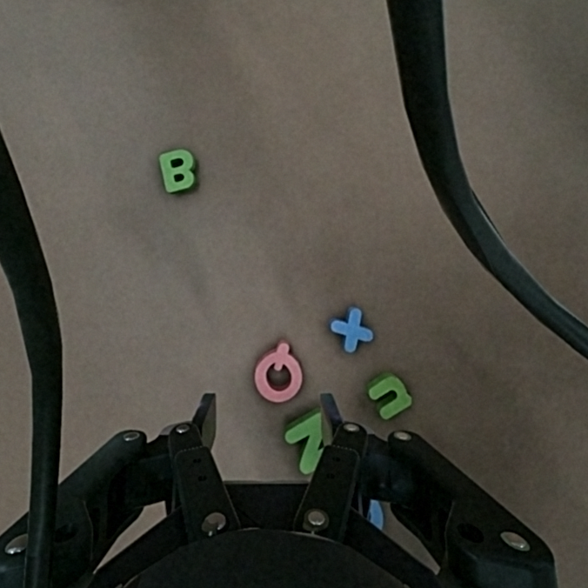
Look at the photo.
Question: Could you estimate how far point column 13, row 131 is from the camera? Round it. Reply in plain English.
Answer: It's about 0.21 m away.

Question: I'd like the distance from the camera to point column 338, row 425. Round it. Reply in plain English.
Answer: The depth is 0.17 m.

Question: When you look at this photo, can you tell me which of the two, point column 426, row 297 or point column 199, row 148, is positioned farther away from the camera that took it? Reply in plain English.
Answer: Probably point column 426, row 297.

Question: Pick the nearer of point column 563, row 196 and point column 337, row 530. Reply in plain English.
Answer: That would be point column 337, row 530.

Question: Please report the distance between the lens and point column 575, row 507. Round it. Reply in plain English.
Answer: Around 0.29 m.

